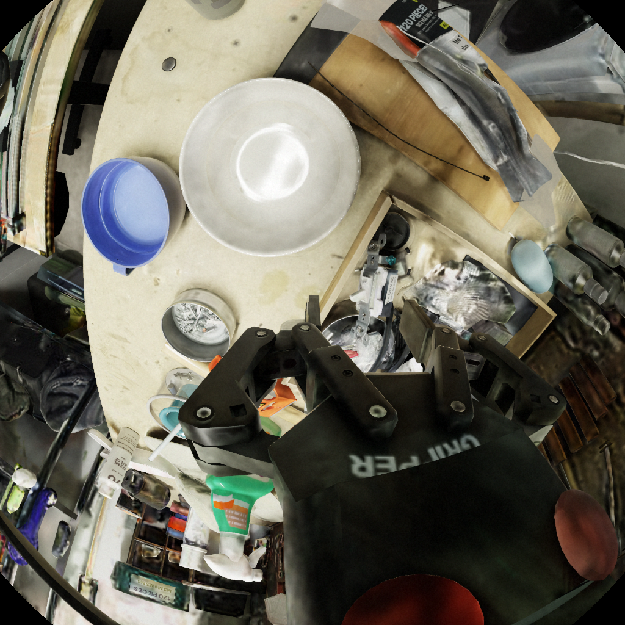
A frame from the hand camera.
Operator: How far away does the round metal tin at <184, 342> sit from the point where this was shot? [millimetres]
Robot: 328 mm.
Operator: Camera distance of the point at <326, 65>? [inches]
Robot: 6.4 in.
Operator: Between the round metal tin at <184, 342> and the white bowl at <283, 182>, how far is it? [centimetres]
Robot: 22.7 cm.
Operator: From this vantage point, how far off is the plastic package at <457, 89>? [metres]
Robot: 0.152 m.
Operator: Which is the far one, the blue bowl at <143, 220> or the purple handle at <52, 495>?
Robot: The purple handle.
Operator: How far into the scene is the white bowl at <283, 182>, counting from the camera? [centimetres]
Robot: 23.6 cm.
